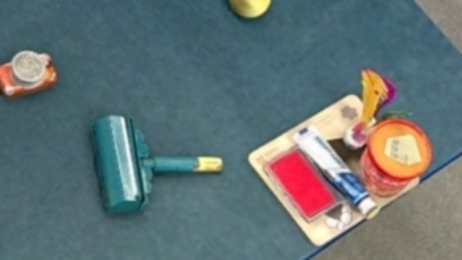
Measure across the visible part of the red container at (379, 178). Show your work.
Real size: about 9.2 cm
Endpoints: (357, 163), (398, 192)
Apparent size = sqrt((398 - 357)^2 + (192 - 163)^2) = 50 px
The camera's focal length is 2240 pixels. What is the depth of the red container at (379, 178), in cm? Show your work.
Depth = focal length * real size / apparent size = 2240 * 9.2 / 50 = 412.2 cm
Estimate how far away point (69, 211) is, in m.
3.921
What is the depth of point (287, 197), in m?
4.012
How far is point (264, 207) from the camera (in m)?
4.008
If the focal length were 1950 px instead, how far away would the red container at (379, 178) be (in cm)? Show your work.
Depth = focal length * real size / apparent size = 1950 * 9.2 / 50 = 358.8 cm
